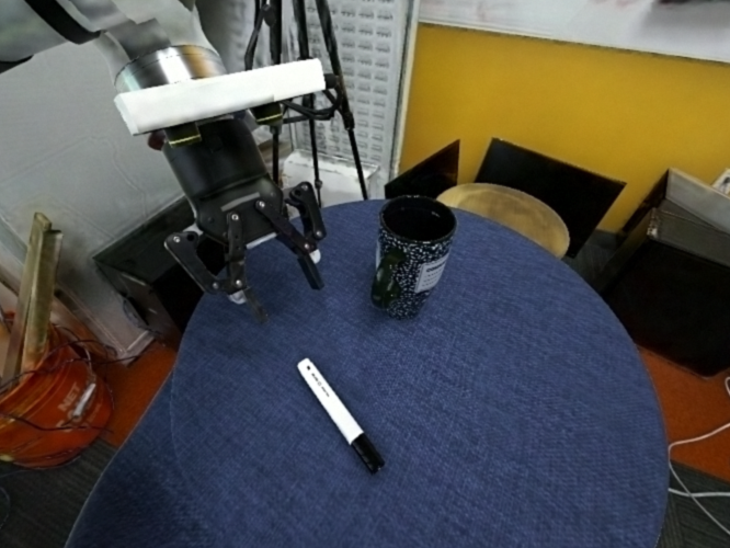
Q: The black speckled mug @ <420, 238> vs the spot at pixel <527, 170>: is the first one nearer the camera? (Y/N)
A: Y
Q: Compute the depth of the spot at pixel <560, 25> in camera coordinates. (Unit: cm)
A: Somewhere near 115.8 cm.
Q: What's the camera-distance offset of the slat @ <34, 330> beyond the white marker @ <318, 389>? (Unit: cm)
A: by 38.6 cm
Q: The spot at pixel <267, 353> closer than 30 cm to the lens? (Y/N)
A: N
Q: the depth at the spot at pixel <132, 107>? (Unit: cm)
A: That's 17.6 cm.
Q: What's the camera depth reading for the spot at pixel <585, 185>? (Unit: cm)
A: Somewhere near 127.2 cm.
